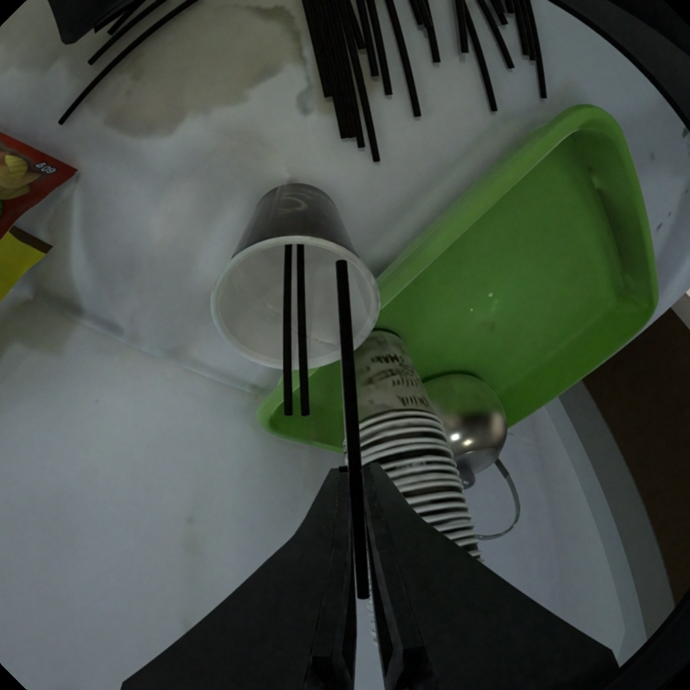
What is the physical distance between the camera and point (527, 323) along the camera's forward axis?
0.916 feet

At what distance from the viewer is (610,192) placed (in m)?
0.164

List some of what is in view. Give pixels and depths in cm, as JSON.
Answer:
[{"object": "black straw", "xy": [333, 41], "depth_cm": 11.0}, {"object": "green plastic tray", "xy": [579, 223], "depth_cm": 20.0}]

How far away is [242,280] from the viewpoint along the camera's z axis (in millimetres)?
162

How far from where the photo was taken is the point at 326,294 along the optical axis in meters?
0.180

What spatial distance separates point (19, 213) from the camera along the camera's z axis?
0.103m

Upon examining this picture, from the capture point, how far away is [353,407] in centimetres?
9.7

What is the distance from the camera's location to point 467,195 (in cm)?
17.3

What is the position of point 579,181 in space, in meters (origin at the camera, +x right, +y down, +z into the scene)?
(0.173, -0.121, 0.174)

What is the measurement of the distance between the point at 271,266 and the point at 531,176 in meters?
0.186

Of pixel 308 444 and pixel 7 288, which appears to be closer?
pixel 7 288

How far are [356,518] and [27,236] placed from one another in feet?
0.910

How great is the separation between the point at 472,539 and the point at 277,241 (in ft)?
0.569

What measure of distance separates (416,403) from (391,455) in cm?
4.2

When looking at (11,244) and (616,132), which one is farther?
(11,244)

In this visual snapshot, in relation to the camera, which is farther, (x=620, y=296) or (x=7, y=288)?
(x=620, y=296)

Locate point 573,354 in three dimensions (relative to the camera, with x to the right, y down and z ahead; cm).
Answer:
(26.3, 1.1, 30.8)

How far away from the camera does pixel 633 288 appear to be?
246 mm
